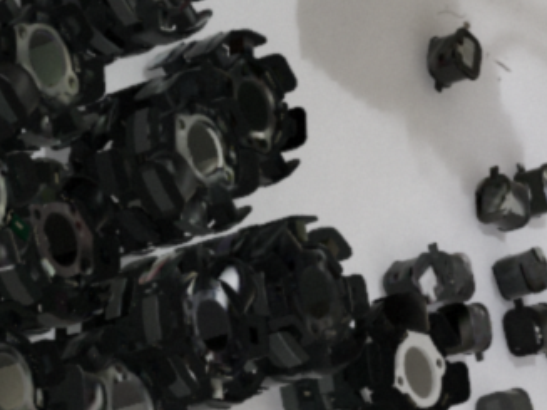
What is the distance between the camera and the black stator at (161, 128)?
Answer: around 2.61 m
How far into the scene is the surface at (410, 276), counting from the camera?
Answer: around 2.84 m
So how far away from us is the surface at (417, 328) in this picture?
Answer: around 2.74 m
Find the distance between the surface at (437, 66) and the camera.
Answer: around 2.94 m
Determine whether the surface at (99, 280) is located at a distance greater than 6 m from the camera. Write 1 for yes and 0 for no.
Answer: 0
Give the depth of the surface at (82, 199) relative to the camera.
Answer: around 2.57 m
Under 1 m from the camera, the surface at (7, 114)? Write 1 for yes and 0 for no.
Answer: 0
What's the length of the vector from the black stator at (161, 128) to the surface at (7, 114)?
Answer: around 0.09 m
